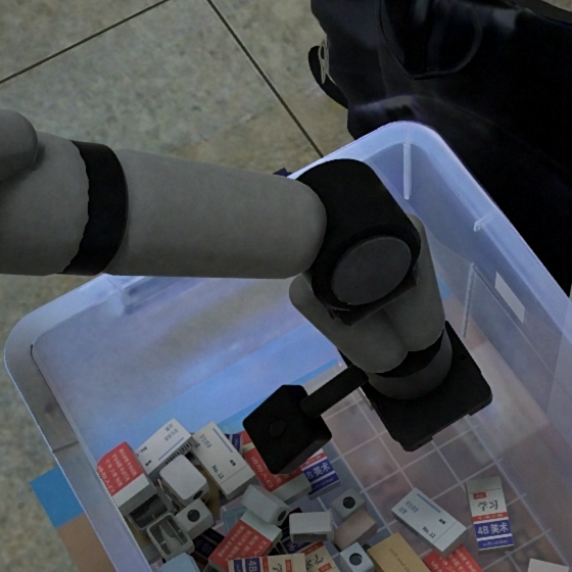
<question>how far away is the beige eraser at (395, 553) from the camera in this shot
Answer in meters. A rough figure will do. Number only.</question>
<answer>1.04</answer>
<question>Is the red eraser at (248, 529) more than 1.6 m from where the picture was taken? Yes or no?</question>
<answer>No.</answer>
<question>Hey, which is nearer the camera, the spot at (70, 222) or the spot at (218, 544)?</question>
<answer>spot at (70, 222)</answer>
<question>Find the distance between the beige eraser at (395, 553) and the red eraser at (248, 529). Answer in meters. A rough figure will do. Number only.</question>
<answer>0.10</answer>
